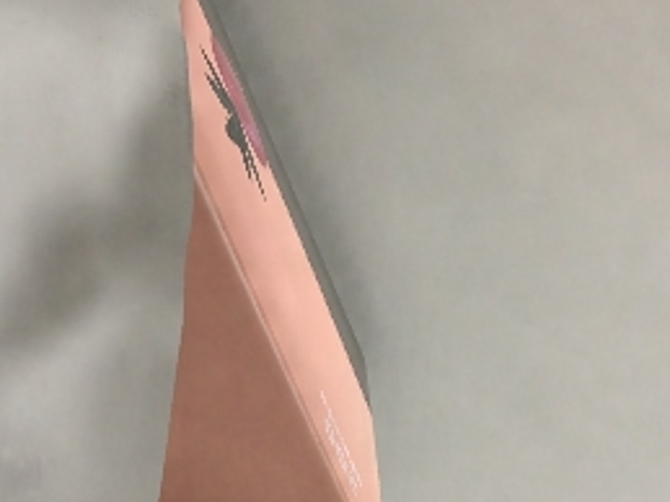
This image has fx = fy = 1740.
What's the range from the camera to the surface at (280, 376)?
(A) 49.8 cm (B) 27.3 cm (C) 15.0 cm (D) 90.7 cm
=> B
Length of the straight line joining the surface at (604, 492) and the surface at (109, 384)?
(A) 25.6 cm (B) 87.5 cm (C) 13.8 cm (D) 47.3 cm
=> A
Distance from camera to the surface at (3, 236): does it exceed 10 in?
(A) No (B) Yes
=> A
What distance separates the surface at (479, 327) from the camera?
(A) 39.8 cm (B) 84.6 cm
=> A
